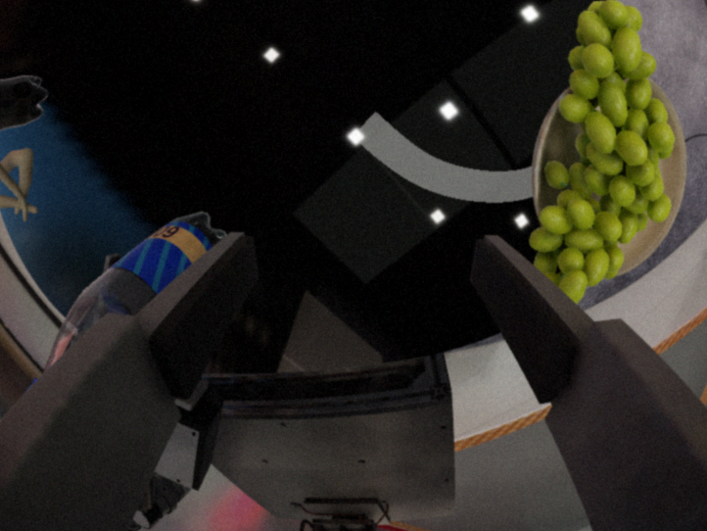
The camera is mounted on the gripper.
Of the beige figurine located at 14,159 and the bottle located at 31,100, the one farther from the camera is the beige figurine.
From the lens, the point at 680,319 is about 0.746 m away.
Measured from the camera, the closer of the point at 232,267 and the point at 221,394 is the point at 232,267.
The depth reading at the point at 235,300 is 0.067 m.
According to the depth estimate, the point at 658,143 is 0.120 m from the camera.
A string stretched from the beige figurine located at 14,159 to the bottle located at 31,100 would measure 0.095 m.
